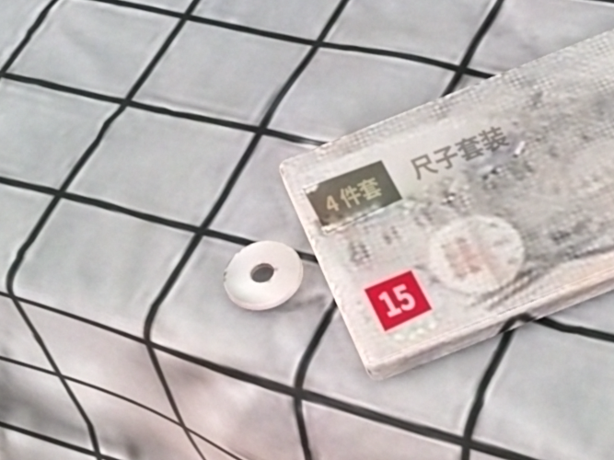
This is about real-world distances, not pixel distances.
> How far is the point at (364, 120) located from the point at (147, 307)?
approximately 8.5 cm
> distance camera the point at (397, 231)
approximately 41.3 cm
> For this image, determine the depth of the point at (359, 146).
approximately 43.5 cm
